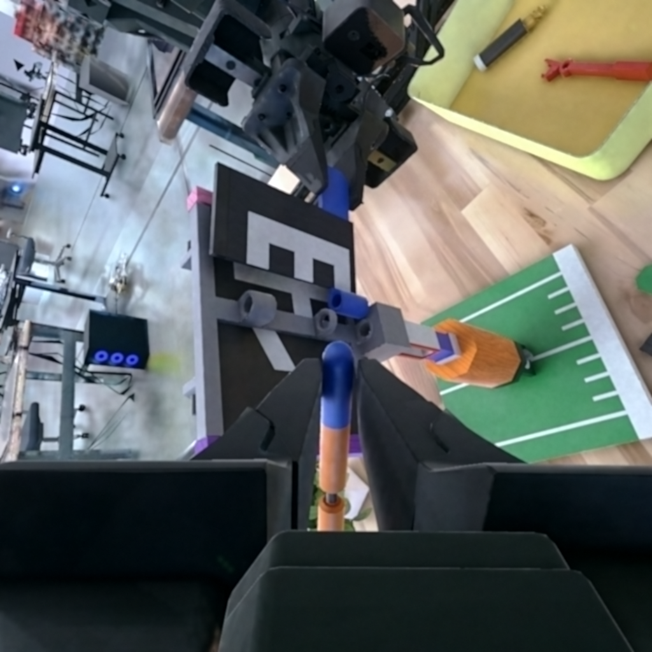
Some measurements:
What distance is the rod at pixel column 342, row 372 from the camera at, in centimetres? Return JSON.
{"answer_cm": 11}
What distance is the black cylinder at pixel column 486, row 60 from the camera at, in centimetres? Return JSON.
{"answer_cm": 48}
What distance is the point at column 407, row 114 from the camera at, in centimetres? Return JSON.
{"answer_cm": 58}
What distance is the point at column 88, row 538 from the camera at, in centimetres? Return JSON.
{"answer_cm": 4}
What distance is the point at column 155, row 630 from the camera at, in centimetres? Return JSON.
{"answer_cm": 4}
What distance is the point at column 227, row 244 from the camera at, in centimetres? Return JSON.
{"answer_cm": 21}
